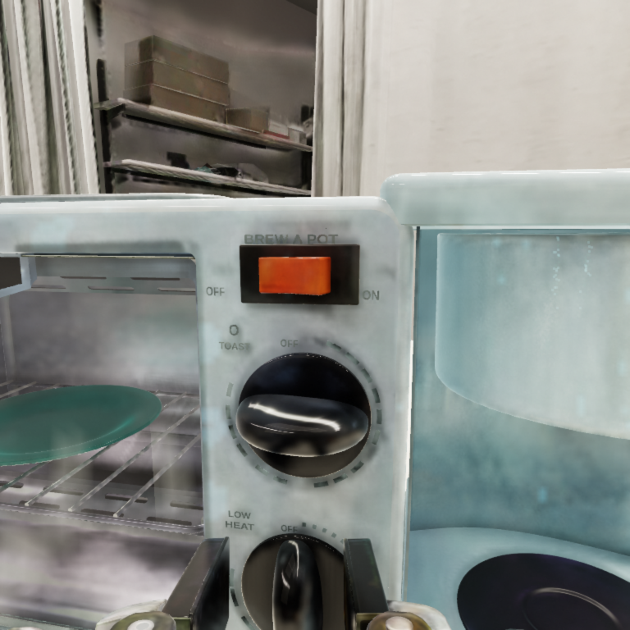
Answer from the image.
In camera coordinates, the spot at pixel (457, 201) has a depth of 11.4 centimeters.
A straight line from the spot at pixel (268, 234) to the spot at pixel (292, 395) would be 4.3 centimeters long.
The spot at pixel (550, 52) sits 94.7 centimeters from the camera.
